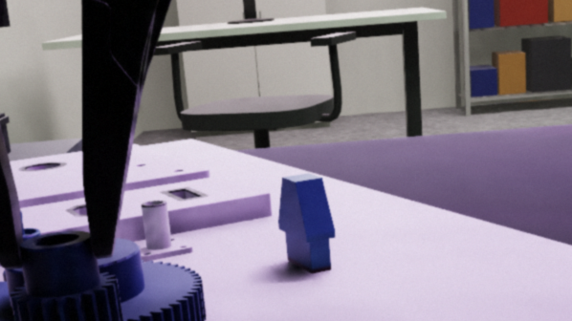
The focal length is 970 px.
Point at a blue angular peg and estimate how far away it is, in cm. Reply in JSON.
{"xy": [316, 230], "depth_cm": 27.8}
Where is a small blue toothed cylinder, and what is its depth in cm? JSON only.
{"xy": [70, 290], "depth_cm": 19.7}
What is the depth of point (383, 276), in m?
0.28
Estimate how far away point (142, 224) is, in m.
0.34
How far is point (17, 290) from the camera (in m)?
0.21
